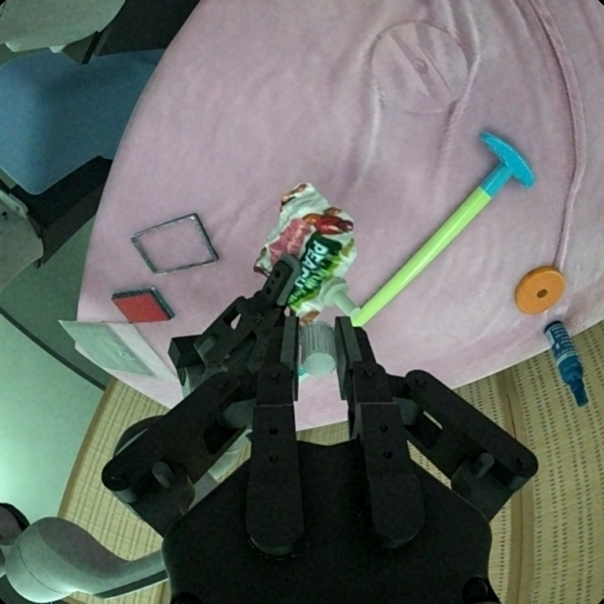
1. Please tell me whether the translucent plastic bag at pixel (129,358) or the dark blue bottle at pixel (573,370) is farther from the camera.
Of the translucent plastic bag at pixel (129,358) and the dark blue bottle at pixel (573,370), the more remote from the camera is the translucent plastic bag.
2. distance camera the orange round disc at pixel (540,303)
The camera is separated from the orange round disc at pixel (540,303) by 32.6 centimeters.
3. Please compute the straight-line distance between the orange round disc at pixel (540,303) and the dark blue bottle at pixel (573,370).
Between the orange round disc at pixel (540,303) and the dark blue bottle at pixel (573,370), the distance is 11.9 centimeters.
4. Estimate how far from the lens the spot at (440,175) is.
The distance between the lens and the spot at (440,175) is 25.7 centimeters.
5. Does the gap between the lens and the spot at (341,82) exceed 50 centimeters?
No.
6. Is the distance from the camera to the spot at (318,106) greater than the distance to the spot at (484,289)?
No.
